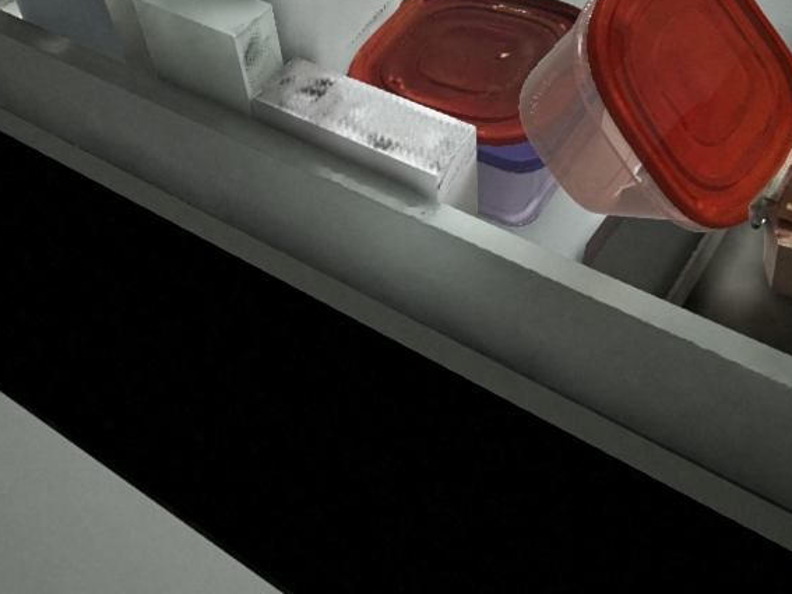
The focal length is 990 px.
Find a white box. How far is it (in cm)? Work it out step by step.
Pixel: (416, 144)
Endpoints: (269, 82), (477, 173)
Apparent size = √((477 − 269)² + (173 − 82)²) = 227 px
True size ≈ 14.8 cm
Distance = focal length × true size / apparent size = 990 × 14.8 / 227 = 64.5 cm
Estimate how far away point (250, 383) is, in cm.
96.8
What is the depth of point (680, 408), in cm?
53.9
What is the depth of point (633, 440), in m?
0.585
